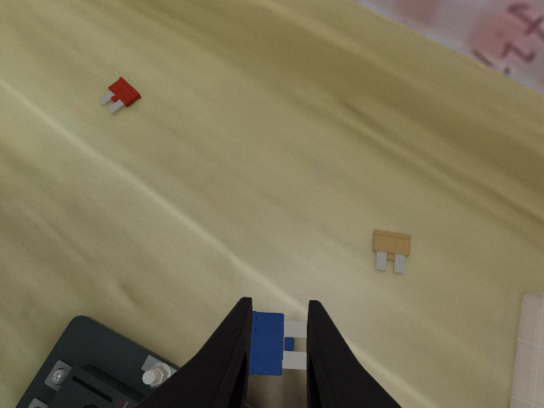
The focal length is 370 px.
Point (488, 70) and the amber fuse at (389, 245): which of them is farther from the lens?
point (488, 70)

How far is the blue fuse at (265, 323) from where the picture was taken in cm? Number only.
11.1

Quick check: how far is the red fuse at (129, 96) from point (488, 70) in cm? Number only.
21.3

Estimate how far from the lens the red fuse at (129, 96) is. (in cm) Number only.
21.4

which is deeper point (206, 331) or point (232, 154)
point (232, 154)

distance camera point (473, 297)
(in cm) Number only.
17.3

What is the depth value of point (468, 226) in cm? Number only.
18.6

